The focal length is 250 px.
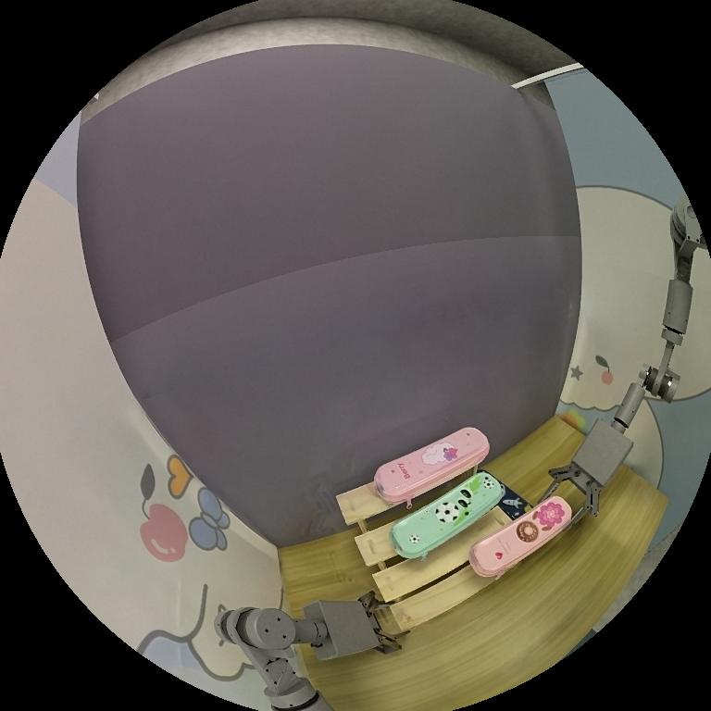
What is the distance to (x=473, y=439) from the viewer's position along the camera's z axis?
407 millimetres

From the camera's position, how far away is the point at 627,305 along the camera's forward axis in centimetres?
37.6

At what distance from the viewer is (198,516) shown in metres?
0.323

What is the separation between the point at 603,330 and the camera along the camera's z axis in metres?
0.471

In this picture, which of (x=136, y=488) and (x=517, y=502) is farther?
(x=517, y=502)

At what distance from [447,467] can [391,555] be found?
18.1cm

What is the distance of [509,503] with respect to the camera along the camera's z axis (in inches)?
18.01

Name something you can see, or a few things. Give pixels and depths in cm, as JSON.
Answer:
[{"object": "pink pencil case", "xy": [494, 546], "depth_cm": 29.0}, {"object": "mint green pencil case", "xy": [406, 537], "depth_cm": 32.3}]

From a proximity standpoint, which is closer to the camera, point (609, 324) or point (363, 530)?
point (363, 530)

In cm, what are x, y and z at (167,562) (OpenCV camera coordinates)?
(-26.4, 29.0, 19.8)

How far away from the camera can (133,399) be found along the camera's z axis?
0.295m

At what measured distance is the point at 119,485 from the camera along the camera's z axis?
0.199 m

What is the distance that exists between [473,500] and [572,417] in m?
0.600

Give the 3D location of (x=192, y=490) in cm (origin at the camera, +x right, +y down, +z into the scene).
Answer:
(-29.3, 24.2, 34.5)

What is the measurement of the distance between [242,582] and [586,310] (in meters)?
1.069

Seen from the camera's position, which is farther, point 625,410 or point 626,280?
point 626,280

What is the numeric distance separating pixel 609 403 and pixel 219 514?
1.044m

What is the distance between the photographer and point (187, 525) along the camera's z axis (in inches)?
11.22
